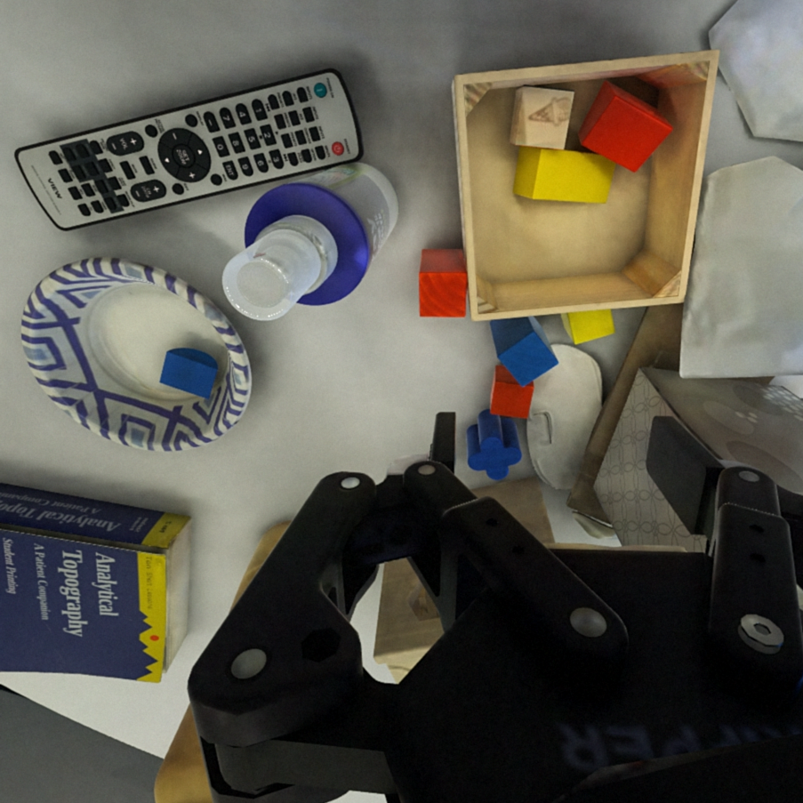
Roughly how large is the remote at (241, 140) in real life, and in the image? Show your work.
True size: about 20.6 cm
Endpoints: (33, 194), (356, 111)
Size in pixels = sqrt((356 - 33)^2 + (194 - 111)^2) = 333 px
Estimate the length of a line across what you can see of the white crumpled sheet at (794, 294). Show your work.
True size: about 11.8 cm
Endpoints: (794, 167), (794, 375)
Size in pixels = 375 - 167 = 208 px
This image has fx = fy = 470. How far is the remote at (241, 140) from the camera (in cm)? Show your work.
Distance from the camera = focal length * true size / size in pixels = 470 * 20.6 / 333 = 29.1 cm
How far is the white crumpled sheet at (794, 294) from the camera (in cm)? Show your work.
Distance from the camera = focal length * true size / size in pixels = 470 * 11.8 / 208 = 26.7 cm
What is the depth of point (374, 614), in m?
0.51
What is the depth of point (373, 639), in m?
0.53
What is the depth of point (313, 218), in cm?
18.3
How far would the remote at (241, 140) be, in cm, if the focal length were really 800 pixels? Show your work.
Distance from the camera = focal length * true size / size in pixels = 800 * 20.6 / 333 = 49.5 cm
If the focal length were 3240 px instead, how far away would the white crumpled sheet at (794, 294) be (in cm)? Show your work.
Distance from the camera = focal length * true size / size in pixels = 3240 * 11.8 / 208 = 183.8 cm
